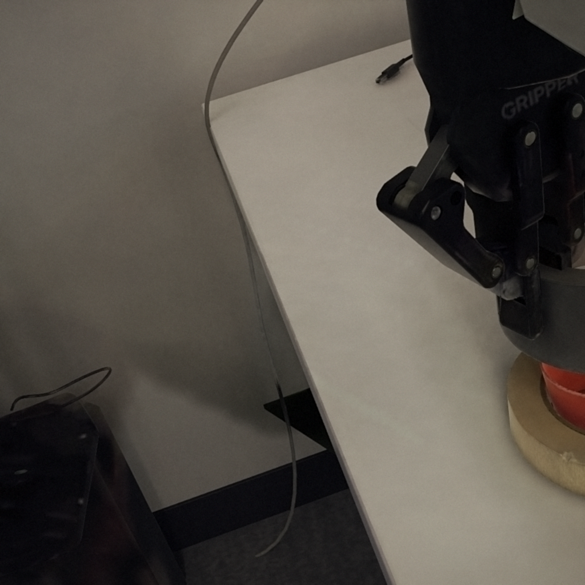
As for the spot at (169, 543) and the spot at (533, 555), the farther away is the spot at (169, 543).
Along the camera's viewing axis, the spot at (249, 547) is 134.9 cm out.
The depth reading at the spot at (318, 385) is 51.5 cm.
